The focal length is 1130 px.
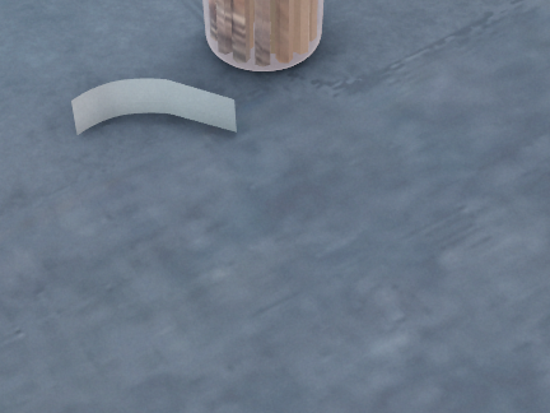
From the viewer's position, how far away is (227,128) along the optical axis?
1.543 feet

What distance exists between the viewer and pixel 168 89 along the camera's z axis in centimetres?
46.8

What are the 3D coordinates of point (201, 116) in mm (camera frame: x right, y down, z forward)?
(-31, -38, 471)

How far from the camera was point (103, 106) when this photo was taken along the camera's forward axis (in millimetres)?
470

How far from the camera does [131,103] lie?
0.474 metres

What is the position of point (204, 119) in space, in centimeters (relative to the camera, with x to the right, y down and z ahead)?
(-3.0, -3.7, 47.2)

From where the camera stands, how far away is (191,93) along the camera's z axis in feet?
1.522

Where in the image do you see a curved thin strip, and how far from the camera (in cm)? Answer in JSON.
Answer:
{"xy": [105, 96], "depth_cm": 46.7}

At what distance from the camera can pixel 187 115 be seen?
1.556ft

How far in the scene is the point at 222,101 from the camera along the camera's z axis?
0.459m

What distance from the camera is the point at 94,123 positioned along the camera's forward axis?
472 mm
